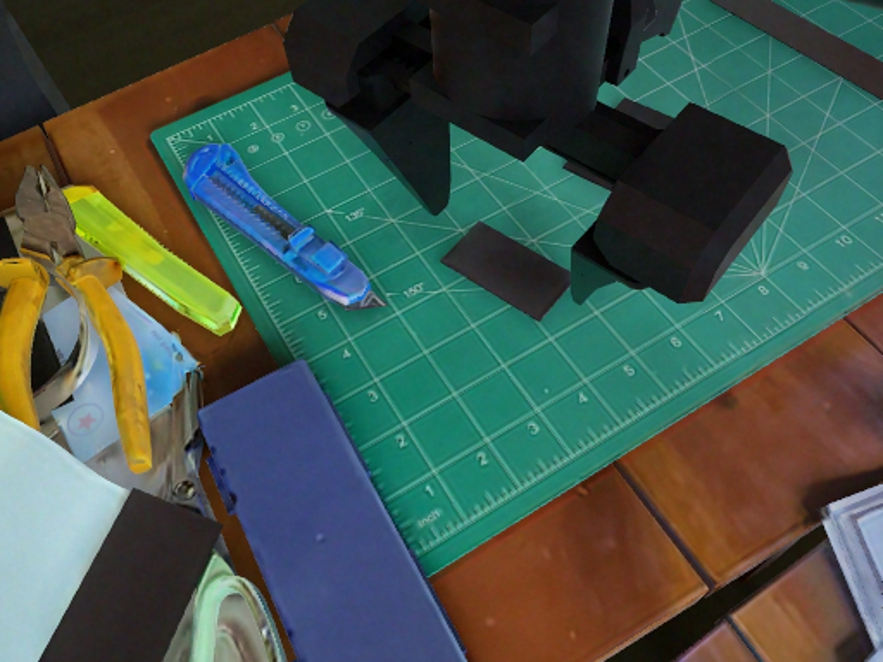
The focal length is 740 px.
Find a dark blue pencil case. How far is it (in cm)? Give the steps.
Location: (345, 559)
Opposite edges: (262, 573), (384, 507)
Size in pixels = √((384 - 262)² + (573 - 507)²) = 139 px
Actual size ≈ 4.9 cm
Depth = focal length × actual size / size in pixels = 740 × 4.9 / 139 = 26.1 cm
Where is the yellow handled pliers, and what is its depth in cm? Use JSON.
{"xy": [23, 288], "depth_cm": 33.2}
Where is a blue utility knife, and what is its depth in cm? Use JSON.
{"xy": [237, 188], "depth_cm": 39.0}
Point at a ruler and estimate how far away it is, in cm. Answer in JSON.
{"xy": [776, 18], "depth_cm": 43.7}
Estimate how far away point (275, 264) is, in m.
0.368
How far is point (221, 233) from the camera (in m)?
0.381
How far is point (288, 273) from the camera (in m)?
0.365
